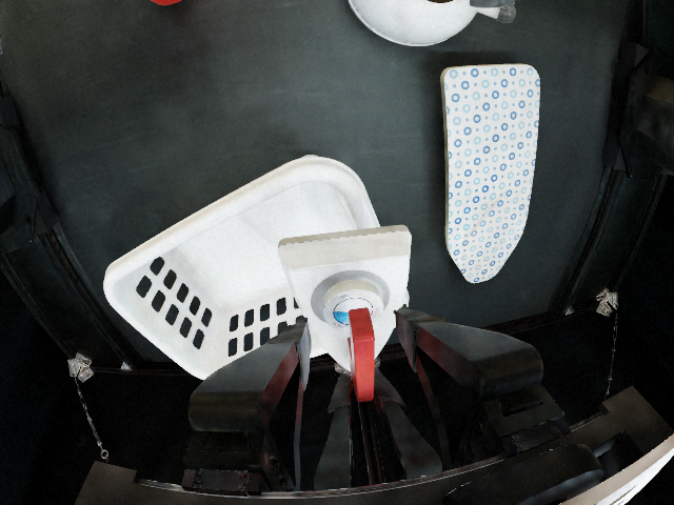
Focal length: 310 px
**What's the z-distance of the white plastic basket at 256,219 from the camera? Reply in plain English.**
Looking through the camera, the white plastic basket at 256,219 is about 0.344 meters away.

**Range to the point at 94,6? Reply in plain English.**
From where the picture was taken, the point at 94,6 is about 0.177 meters away.

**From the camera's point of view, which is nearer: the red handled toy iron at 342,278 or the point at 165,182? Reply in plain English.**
Of the red handled toy iron at 342,278 and the point at 165,182, the one in front from the camera's view is the red handled toy iron at 342,278.

